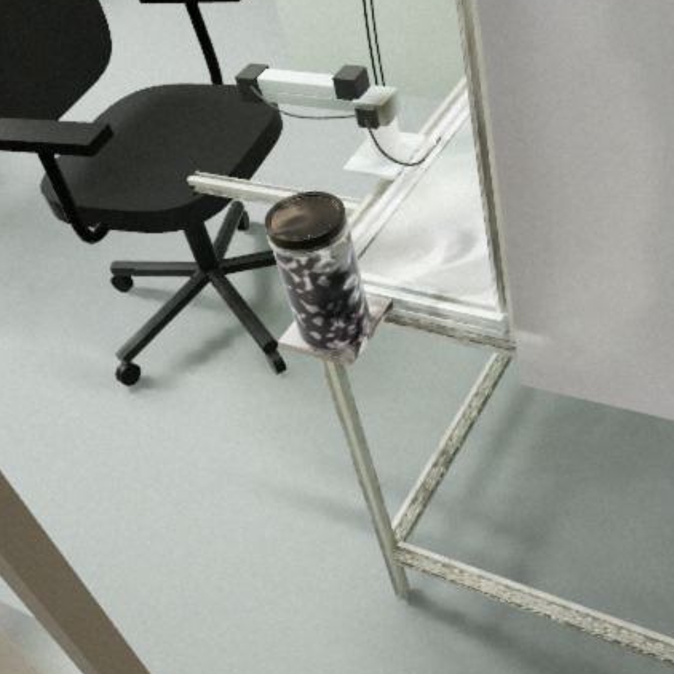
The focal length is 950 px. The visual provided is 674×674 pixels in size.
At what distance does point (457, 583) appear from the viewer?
1542mm

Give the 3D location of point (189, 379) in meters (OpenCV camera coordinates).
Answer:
(-0.347, 0.100, 2.237)

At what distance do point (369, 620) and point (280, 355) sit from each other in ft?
2.262

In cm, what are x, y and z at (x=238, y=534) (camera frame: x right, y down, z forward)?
(-19.5, 39.1, 187.7)

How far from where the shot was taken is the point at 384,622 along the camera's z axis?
1668 mm

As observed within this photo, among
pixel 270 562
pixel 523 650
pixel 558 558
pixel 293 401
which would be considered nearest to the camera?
pixel 523 650

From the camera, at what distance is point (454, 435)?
1.758m

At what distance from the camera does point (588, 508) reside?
1746mm

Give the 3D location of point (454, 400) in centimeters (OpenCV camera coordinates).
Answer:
(25.0, 13.4, 201.2)

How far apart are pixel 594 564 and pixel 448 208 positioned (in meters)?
0.789

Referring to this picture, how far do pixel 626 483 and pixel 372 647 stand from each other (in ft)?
1.859

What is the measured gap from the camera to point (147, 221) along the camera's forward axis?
1920mm

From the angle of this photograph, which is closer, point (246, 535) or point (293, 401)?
point (246, 535)

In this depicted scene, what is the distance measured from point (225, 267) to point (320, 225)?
1.374 meters

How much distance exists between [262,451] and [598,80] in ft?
4.563

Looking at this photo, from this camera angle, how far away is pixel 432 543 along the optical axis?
1.764m

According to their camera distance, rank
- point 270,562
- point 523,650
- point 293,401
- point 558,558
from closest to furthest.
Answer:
point 523,650
point 558,558
point 270,562
point 293,401

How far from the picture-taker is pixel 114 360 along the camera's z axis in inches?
92.33

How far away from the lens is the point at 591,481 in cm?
178.8

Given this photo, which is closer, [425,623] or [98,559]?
[425,623]

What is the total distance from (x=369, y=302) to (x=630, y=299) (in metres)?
0.319

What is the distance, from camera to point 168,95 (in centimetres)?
224.4

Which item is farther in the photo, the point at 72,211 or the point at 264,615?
the point at 72,211
